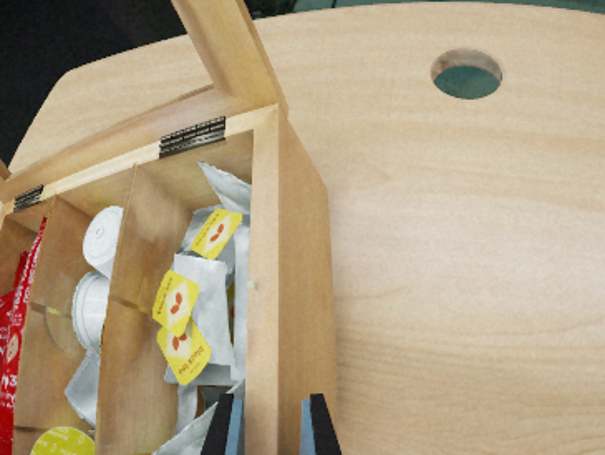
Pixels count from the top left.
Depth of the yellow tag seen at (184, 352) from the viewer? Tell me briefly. The yellow tag seen at (184, 352) sits about 6.1 in away.
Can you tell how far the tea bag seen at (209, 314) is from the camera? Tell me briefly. The tea bag seen at (209, 314) sits about 6.1 in away.
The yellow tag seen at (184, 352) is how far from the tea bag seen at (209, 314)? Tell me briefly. It comes to 0.8 in.
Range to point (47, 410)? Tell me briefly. Close to 6.3 in.
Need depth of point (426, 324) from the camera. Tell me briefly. Approximately 6.9 in.
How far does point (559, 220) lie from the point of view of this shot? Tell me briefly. Around 6.7 in.
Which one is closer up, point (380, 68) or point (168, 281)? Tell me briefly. The nearer one is point (168, 281).
